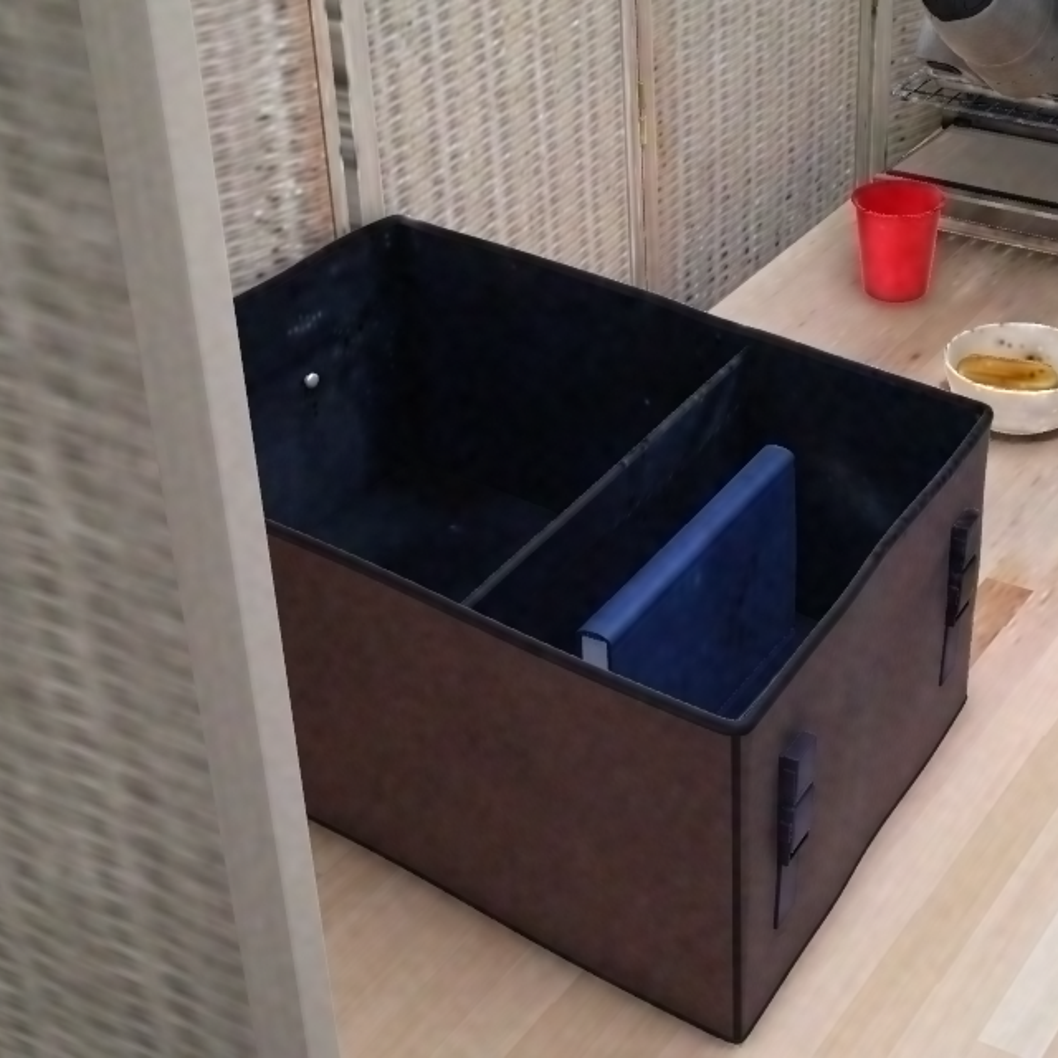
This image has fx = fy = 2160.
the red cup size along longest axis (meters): 0.1
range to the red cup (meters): 1.8
